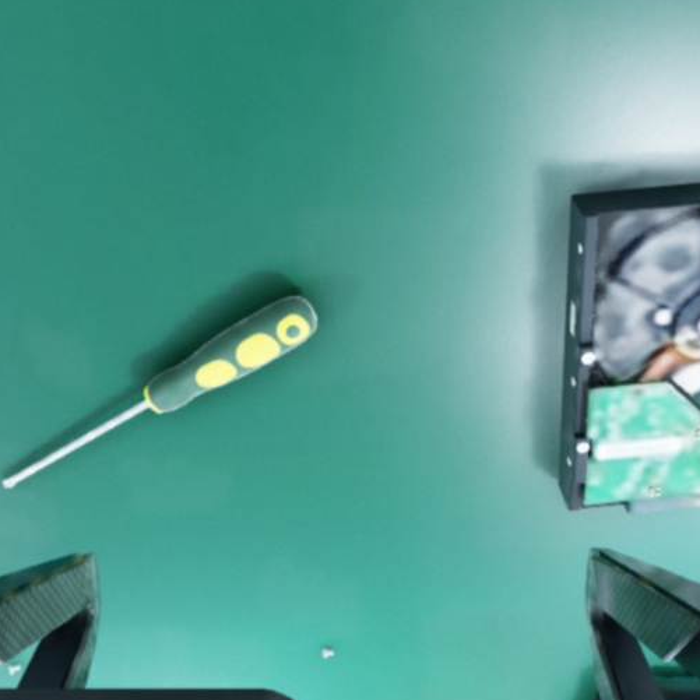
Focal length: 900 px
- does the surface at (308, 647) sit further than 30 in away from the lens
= no
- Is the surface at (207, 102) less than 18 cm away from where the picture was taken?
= no
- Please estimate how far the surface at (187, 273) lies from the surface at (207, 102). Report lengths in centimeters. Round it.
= 7
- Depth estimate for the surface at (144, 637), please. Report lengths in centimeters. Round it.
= 46
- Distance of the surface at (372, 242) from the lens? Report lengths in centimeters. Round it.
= 35
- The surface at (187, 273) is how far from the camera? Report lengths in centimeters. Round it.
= 35
